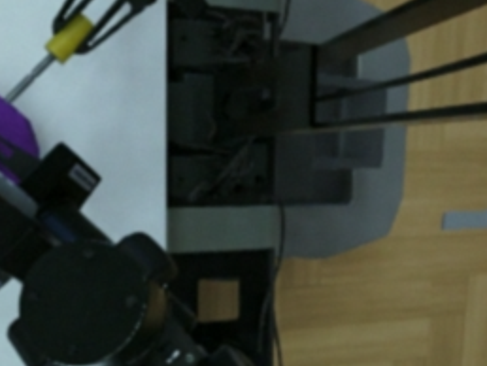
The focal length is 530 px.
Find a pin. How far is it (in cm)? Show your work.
Pixel: (65, 48)
Opposite edges: (5, 102), (88, 19)
Span in the image = √((88 - 5)² + (102 - 19)²) = 117 px
Real span ≈ 8.3 cm
Depth = focal length · real span / span in the image = 530 · 8.3 / 117 = 37.6 cm
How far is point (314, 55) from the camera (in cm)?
39.5
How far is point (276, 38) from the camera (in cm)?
65.5
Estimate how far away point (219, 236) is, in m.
0.655
